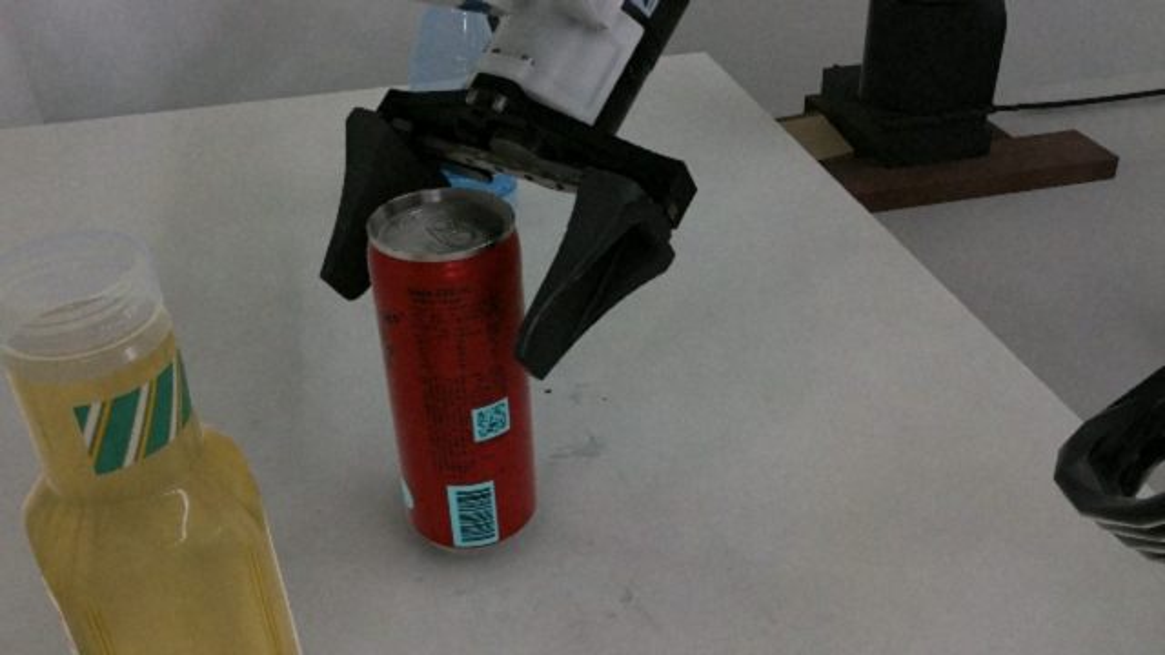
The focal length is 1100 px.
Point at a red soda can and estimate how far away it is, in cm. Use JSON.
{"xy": [488, 495], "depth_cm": 44.6}
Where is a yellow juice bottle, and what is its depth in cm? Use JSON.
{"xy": [181, 541], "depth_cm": 29.3}
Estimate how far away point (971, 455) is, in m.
0.514
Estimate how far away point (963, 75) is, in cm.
80.3
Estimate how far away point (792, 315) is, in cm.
62.0
